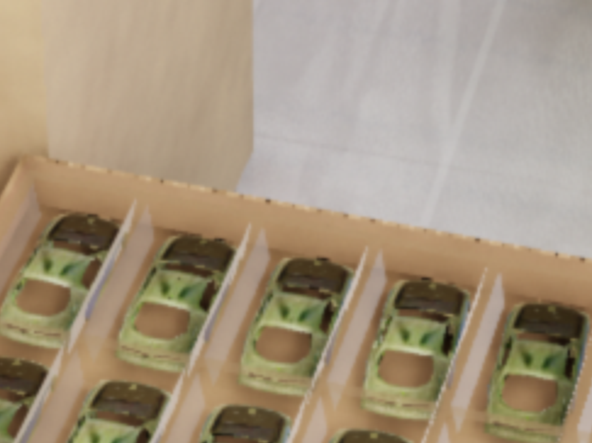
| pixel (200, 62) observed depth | 2.82 metres |
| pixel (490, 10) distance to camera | 3.20 metres |
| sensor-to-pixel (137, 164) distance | 2.69 metres |
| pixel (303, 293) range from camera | 2.40 metres |
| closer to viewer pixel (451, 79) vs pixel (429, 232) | Pixel (429, 232) |
